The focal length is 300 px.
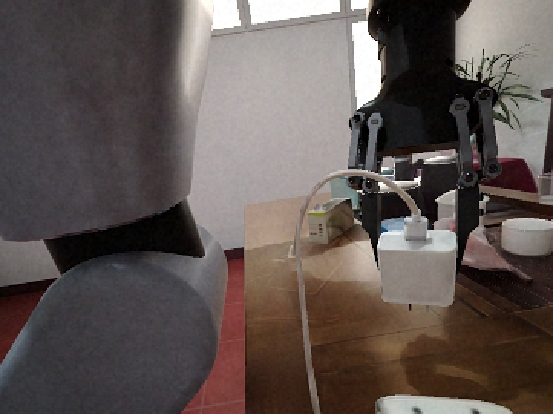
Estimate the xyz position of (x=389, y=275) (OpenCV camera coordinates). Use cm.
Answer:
(8.5, 5.4, 22.6)

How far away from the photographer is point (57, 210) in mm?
181

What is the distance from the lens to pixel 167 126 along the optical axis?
21.1 centimetres

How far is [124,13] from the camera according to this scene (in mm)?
163

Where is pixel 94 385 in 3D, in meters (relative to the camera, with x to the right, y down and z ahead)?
(-0.138, 0.137, 0.209)

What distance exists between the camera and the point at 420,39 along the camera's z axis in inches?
8.44

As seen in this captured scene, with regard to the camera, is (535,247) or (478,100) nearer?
(478,100)

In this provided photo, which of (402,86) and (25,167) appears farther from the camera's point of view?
(402,86)

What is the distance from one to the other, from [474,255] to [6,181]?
1.965 ft

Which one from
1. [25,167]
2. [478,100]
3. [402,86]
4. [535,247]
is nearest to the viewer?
[25,167]

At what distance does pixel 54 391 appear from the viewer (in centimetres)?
20.7

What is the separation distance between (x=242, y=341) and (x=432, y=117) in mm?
1498

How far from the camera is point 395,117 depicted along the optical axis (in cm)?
22.9

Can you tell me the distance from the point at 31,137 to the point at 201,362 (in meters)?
0.182

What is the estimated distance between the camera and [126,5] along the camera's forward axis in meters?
0.162

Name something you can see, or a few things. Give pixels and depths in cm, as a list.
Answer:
- tissue box [333, 220]: 68.5 cm
- green potted plant [478, 77]: 175.0 cm
- white charger adapter [426, 273]: 21.5 cm
- white tea cup [520, 239]: 55.9 cm

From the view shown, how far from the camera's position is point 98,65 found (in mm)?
164

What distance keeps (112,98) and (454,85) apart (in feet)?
0.701
